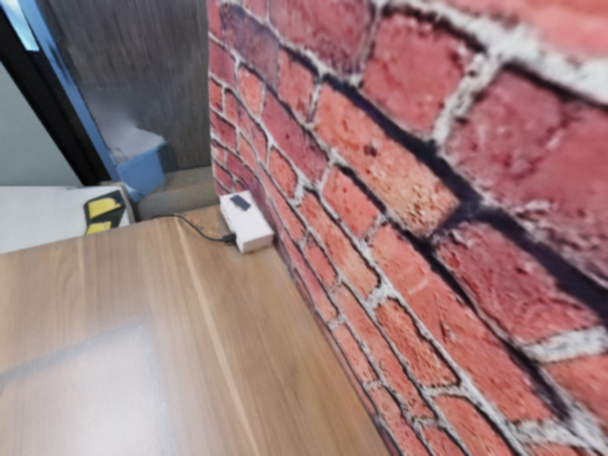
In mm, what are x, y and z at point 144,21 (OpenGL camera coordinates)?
(-761, 988, -1137)

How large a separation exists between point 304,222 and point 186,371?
29.8 centimetres

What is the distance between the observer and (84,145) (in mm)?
1385

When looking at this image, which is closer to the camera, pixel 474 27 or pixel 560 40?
pixel 560 40

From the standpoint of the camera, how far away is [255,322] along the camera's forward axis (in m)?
0.44

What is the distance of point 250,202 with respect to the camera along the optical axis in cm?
54.9

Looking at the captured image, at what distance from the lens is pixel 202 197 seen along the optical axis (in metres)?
1.70

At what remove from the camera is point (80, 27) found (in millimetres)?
1050

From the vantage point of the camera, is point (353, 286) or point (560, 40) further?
point (353, 286)

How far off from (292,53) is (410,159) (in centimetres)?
20.4

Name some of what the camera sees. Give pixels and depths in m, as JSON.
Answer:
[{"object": "white power strip", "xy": [250, 229], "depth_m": 0.503}, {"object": "blue bin", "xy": [153, 174], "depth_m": 1.574}]

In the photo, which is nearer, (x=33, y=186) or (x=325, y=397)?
(x=325, y=397)

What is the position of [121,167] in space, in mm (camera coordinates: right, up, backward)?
(-1045, 345, -1360)

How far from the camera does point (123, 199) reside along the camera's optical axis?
1.33 m

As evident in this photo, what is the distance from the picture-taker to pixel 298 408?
0.37 meters

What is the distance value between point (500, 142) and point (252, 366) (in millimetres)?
428

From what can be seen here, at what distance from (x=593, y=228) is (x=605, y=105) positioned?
0.193ft

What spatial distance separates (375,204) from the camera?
0.820ft
